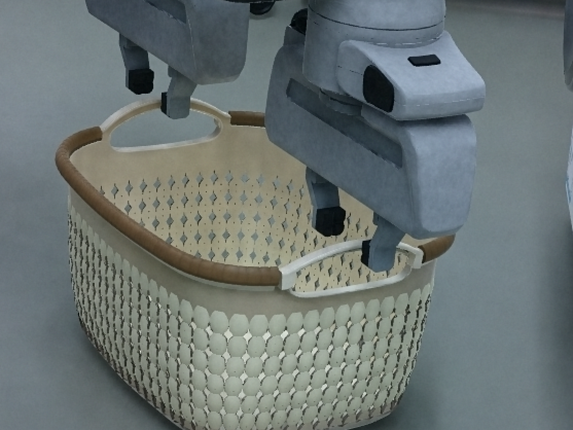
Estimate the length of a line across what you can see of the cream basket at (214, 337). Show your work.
Real size ≈ 30.3 cm
Edges: (55, 165), (406, 386)
Apparent size = √((406 - 55)² + (386 - 165)²) = 415 px
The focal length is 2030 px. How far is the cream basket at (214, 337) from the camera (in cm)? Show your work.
Distance from the camera = focal length × real size / apparent size = 2030 × 30.3 / 415 = 148.2 cm
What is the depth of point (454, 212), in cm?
127.3
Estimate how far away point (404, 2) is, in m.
1.259
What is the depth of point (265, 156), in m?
1.635
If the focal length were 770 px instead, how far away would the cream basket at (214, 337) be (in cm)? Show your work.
Distance from the camera = focal length × real size / apparent size = 770 × 30.3 / 415 = 56.2 cm
